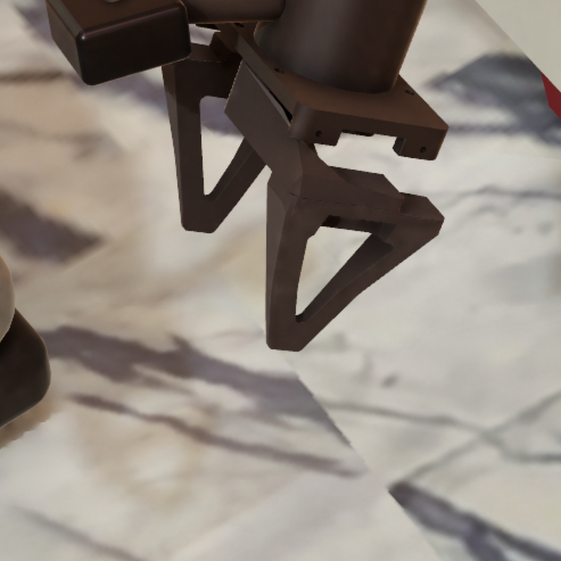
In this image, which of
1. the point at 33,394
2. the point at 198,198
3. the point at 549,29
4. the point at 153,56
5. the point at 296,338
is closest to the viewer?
the point at 153,56

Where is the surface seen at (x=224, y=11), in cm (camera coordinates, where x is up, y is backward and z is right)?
(9.8, -84.5, -2.0)

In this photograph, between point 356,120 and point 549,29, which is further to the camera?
point 549,29

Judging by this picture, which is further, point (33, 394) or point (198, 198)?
point (33, 394)

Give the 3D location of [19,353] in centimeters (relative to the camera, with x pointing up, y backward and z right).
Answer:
(-4.7, -150.0, -16.8)

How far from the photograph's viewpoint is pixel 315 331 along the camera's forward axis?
0.883 meters

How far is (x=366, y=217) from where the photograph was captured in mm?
840

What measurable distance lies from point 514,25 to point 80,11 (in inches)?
36.21

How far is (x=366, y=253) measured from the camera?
2.851 ft

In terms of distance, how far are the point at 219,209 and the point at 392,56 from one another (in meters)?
0.127

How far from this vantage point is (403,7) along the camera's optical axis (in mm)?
849

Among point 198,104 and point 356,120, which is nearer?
point 356,120

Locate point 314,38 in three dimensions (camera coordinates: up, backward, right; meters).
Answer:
(0.089, -0.849, 0.012)

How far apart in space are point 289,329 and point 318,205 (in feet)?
0.220

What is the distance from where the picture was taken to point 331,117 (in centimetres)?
83.3

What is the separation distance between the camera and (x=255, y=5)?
84.9cm

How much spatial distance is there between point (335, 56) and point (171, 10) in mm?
67

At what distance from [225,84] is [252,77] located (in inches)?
2.71

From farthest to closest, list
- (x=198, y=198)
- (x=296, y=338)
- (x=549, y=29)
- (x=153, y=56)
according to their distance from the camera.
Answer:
(x=549, y=29), (x=198, y=198), (x=296, y=338), (x=153, y=56)

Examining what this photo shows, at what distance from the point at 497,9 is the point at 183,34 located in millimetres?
920

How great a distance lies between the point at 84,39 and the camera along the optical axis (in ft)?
2.665

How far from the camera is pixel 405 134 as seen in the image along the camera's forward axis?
0.850 meters

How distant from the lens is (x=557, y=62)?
167.4 cm
